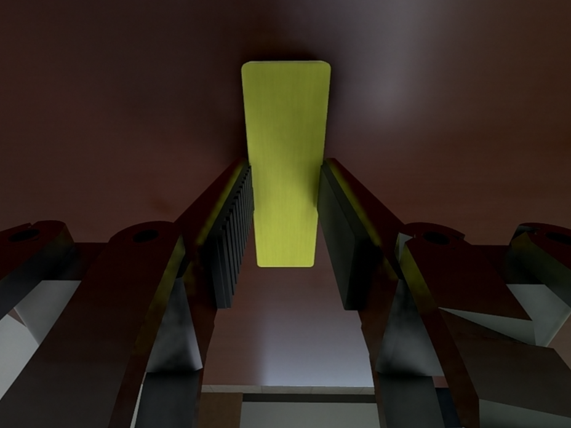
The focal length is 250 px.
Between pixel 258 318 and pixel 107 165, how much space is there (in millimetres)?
176

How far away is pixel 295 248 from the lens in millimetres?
122

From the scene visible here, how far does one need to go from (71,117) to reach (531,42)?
184mm

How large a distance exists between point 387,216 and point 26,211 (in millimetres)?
196

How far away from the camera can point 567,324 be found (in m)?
0.244

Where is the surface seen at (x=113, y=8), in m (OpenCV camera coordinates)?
(-0.058, -0.070, 0.087)

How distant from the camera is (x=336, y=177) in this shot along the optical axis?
85mm

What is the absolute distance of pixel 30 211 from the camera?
0.147 meters

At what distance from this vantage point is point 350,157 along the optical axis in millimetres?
125

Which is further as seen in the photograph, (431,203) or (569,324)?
(569,324)

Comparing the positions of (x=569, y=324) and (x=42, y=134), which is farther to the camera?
(x=569, y=324)

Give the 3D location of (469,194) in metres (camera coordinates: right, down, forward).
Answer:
(0.100, -0.011, 0.141)

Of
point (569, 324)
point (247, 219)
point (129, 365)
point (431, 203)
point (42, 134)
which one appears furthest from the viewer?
point (569, 324)

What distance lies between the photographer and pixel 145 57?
97 millimetres

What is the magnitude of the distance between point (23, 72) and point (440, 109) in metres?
0.169

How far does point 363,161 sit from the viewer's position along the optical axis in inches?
4.99

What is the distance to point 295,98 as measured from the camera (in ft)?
0.284

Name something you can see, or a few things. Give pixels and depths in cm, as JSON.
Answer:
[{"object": "long yellow block", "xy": [291, 96], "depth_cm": 8.6}]
